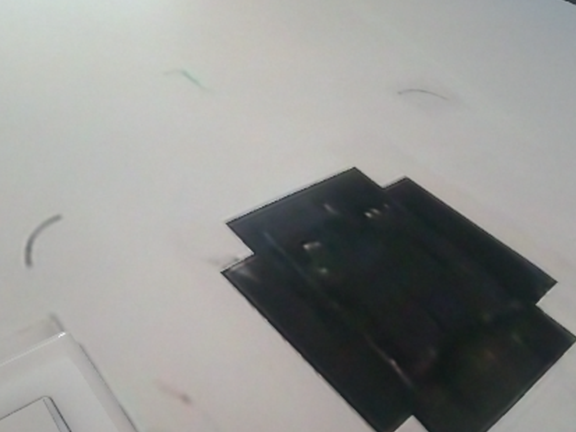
The surface at (525, 181) lies at roughly 379 millimeters from the camera.
For the surface at (195, 322) versus the surface at (98, 410), closer to the camera is the surface at (98, 410).
The surface at (400, 326) has a depth from the camera of 266 millimeters.
The surface at (501, 81) sits 493 millimeters from the camera.
The depth of the surface at (248, 399) is 223 millimeters.
From the viewpoint of this photo, the surface at (297, 34) is 496 millimeters away.
